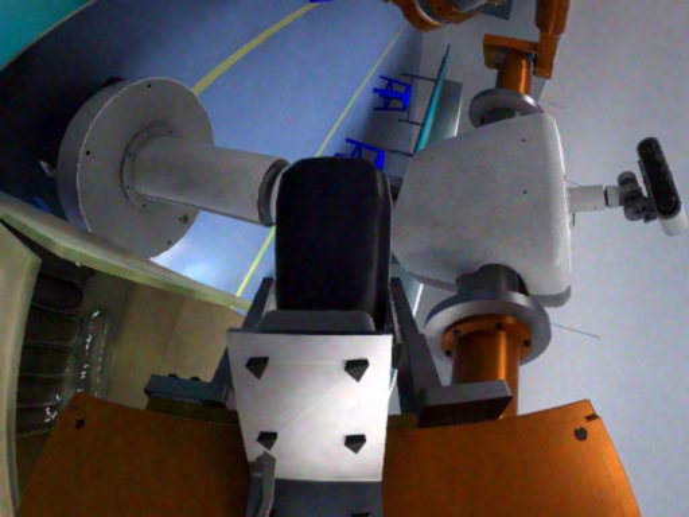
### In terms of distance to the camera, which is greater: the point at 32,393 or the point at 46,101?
The point at 46,101.

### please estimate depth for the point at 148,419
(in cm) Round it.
6 cm.

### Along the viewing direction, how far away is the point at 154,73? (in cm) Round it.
93 cm.

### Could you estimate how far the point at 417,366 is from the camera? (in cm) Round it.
9 cm.

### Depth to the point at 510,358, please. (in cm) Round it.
30 cm.

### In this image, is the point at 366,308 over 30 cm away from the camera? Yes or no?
No.

